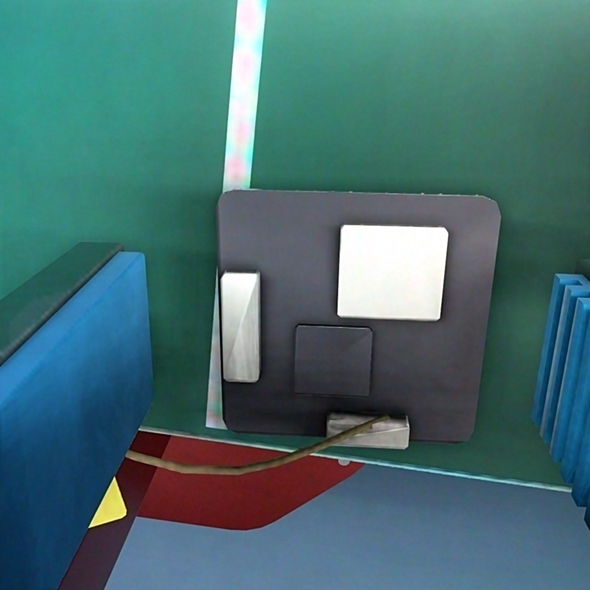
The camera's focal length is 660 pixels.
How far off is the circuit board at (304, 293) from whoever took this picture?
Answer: 9.3 cm
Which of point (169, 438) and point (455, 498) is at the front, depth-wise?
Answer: point (169, 438)
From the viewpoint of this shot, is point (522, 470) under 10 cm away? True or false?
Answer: false
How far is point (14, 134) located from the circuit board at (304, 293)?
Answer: 6.1 cm
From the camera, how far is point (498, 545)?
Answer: 111.0 cm
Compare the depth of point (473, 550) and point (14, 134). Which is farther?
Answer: point (473, 550)
